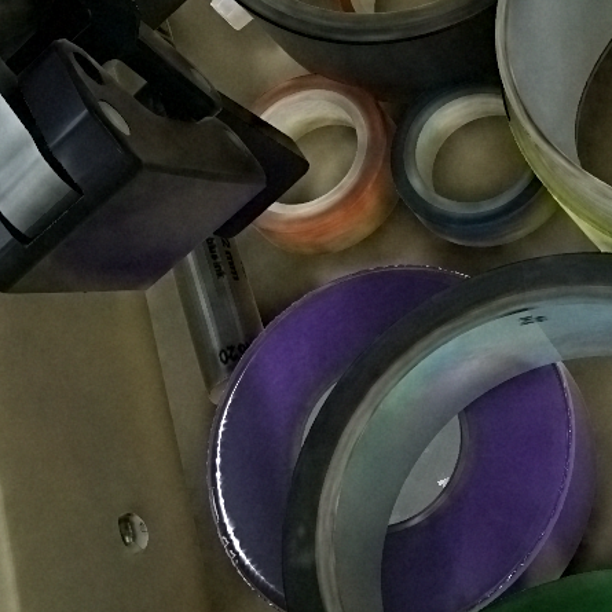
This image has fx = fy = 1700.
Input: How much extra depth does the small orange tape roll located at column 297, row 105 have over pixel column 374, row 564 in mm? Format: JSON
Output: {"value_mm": 61}
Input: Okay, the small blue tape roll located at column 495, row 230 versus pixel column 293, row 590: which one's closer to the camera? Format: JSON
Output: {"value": "pixel column 293, row 590"}
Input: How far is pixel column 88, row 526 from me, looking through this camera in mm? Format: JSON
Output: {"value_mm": 306}
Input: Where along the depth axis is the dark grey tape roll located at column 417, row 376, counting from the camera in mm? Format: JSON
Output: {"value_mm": 299}
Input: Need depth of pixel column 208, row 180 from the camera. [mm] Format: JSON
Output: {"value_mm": 239}
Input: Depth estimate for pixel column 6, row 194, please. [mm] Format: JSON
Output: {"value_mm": 216}
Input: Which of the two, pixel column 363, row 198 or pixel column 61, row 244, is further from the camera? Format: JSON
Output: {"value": "pixel column 363, row 198"}
